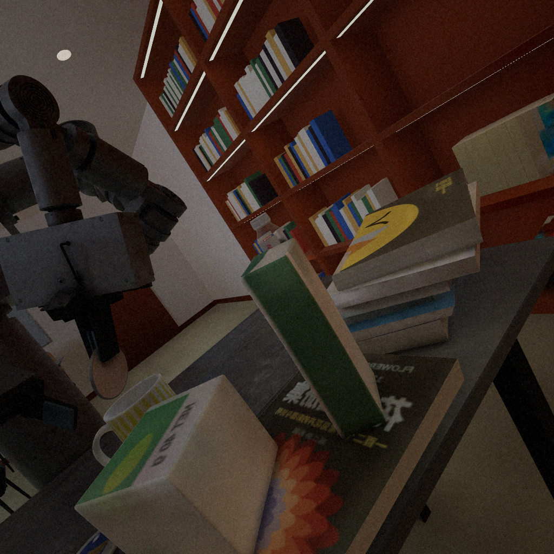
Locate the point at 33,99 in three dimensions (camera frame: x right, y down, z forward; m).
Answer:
(-0.258, -0.189, 0.352)

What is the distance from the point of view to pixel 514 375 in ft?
1.354

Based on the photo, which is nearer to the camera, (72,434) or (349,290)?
(349,290)

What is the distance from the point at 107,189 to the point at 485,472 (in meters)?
1.168

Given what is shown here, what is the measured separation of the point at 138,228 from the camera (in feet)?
1.256

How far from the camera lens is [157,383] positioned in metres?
0.405

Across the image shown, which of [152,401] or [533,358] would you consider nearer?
[152,401]

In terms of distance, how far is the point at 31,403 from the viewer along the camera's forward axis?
1.297ft

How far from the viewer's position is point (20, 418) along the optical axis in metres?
0.596

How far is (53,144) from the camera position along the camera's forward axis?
13.90 inches

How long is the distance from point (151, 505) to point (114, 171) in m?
0.423

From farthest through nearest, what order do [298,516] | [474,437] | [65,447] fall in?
[474,437], [65,447], [298,516]

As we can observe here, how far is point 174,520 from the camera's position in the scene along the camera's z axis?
178mm

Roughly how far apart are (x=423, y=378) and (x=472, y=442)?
1.044m

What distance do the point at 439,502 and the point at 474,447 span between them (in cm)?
20.4

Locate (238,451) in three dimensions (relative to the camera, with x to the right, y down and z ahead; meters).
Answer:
(-0.025, 0.114, 0.216)

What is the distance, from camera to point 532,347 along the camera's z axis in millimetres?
1216
